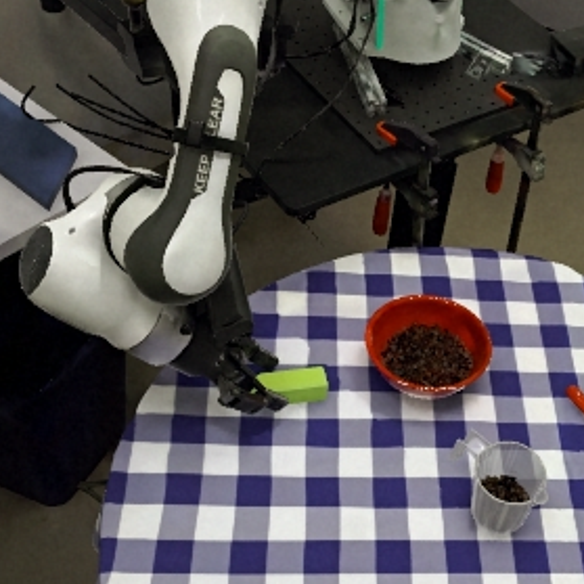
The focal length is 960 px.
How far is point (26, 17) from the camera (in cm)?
203.4
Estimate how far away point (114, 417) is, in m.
1.943
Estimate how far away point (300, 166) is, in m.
1.277
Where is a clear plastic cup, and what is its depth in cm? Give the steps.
Location: (522, 465)
Endpoints: (458, 439), (529, 510)
Span in pixels = sqrt((529 - 458)^2 + (510 - 439)^2) = 100 px
Real span ≈ 11.4 cm
Depth = focal length * real span / span in pixels = 960 * 11.4 / 100 = 109.4 cm
